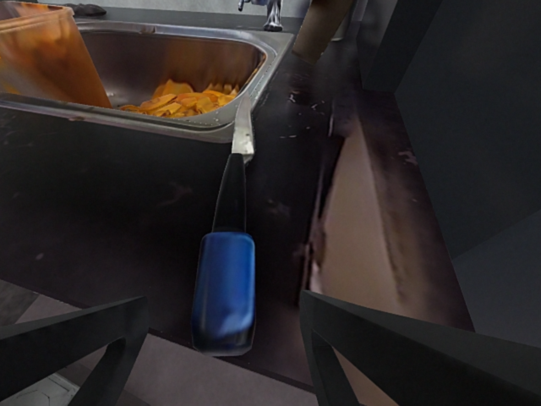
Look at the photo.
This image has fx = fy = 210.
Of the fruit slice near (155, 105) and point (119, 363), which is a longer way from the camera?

The fruit slice near (155, 105) is the more distant one.

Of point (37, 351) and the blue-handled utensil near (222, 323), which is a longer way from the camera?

The blue-handled utensil near (222, 323) is the more distant one.

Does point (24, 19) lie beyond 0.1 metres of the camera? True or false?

True.

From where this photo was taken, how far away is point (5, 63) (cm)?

Roughly 23.4 centimetres.

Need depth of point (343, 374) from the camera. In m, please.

0.060 metres.

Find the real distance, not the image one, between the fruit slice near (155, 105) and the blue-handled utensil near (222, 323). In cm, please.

Somewhere around 33.6 centimetres.

